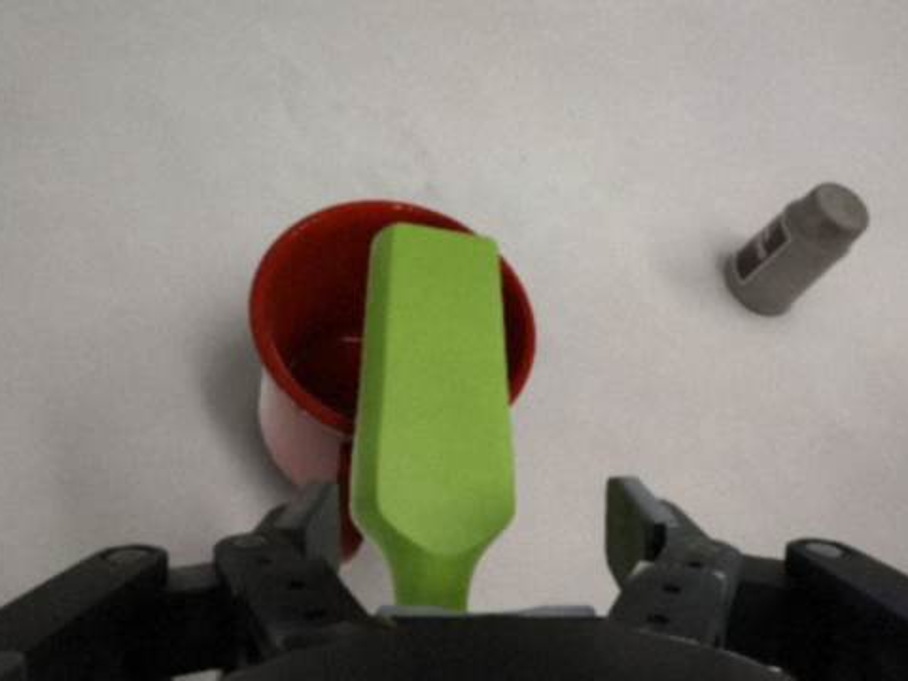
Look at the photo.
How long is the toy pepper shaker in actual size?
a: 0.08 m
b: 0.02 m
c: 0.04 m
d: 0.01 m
a
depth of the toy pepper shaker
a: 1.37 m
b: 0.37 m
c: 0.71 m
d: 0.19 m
b
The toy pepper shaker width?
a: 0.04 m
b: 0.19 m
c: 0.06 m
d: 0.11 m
a
